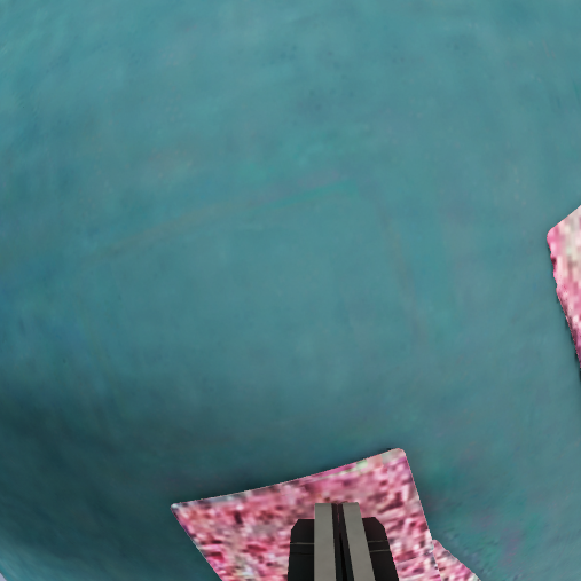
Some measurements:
I want to know how far the surface at (359, 473) is from the surface at (390, 464). (in m) Return JSON.
=> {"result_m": 0.010}
Taking the surface at (359, 574) as the closer one, how much farther is the surface at (390, 464)? (in m) Return JSON.
=> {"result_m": 0.036}
What's the distance to the surface at (232, 557) from the camera position? (in m) Return JSON.
=> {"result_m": 0.115}
Estimate depth: the surface at (359, 473). (in m) Return JSON.
=> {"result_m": 0.106}
Estimate depth: the surface at (229, 500). (in m) Return JSON.
=> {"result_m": 0.111}
